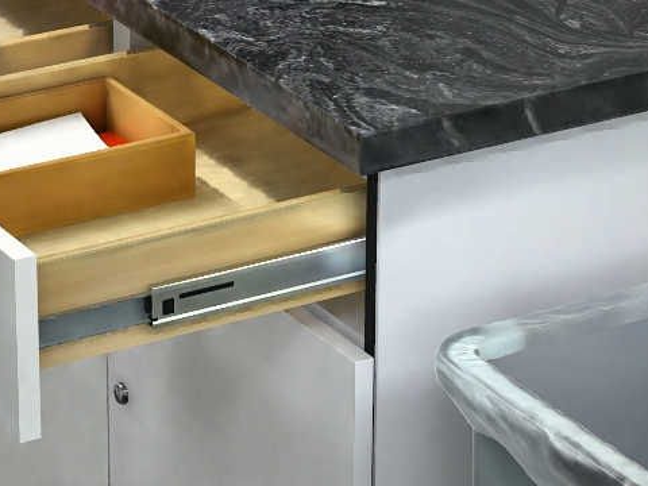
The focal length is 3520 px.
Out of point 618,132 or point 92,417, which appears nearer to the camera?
point 618,132

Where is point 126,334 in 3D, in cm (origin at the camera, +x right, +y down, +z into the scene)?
(-15.8, 7.3, 280.8)

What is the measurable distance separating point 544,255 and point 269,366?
26.2 centimetres

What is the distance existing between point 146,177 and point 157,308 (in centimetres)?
24.7

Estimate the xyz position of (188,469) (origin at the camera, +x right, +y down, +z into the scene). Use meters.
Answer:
(-0.124, 0.207, 3.219)

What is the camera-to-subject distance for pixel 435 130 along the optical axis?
111.57 inches

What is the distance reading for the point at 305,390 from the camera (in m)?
2.99

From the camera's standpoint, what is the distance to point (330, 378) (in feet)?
9.67

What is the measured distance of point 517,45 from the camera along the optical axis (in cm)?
298.2

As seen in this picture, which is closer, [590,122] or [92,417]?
[590,122]

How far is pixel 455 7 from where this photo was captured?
3066mm

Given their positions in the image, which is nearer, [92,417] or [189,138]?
[189,138]

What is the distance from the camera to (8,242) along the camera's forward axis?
2.72 meters

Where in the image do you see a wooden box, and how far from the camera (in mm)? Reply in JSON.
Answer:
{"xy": [64, 199], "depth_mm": 2987}

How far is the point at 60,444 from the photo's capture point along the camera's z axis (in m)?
3.46

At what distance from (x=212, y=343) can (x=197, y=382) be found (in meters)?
0.06

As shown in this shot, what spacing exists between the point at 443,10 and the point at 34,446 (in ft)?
2.38

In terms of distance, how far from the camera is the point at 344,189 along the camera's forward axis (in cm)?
288.0
